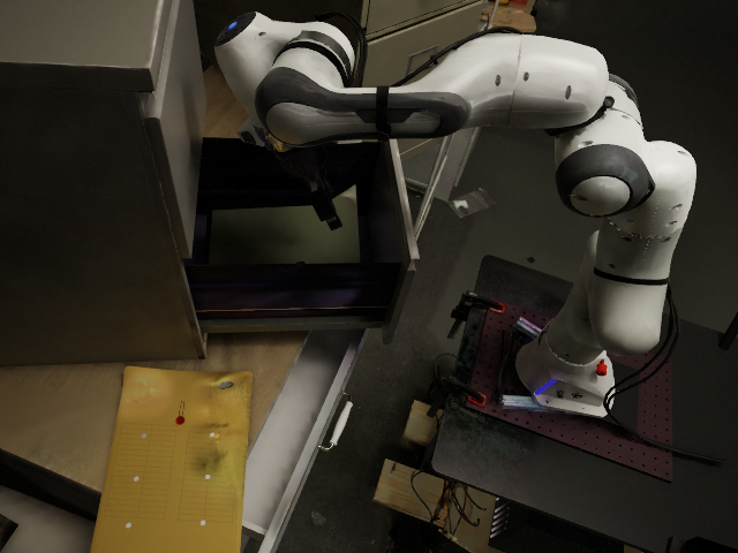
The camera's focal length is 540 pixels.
Q1. Range to the surface at (89, 371)?
A1. Approx. 1066 mm

Q2. What's the depth of the surface at (533, 60) in this frame?
A2. Approx. 629 mm

Q3. Based on this photo, what's the distance between the surface at (671, 490) and the surface at (249, 499)?
A3. Approx. 878 mm

Q4. How much distance lies between the surface at (593, 512) and the surface at (602, 546), point to point?
A4. Approx. 428 mm

Q5. Find the distance between the surface at (671, 490) and the camera.
A5. Approx. 1139 mm

